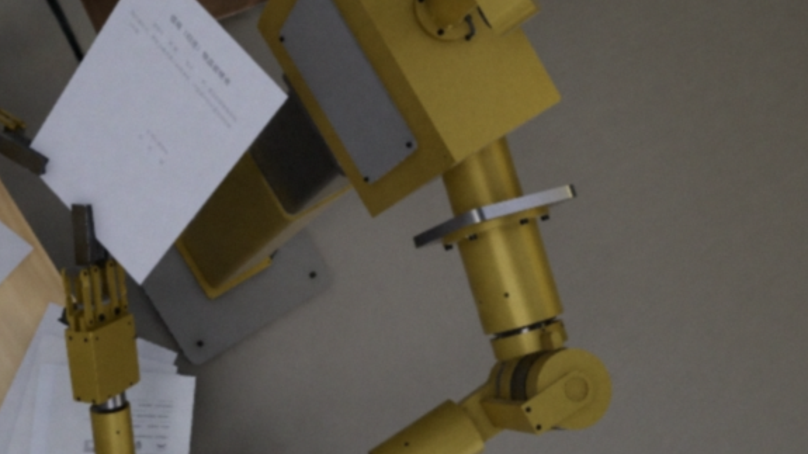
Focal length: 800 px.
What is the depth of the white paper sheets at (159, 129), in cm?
92.7
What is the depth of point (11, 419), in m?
1.20
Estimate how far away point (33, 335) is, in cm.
122.9
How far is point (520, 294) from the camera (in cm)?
95.4
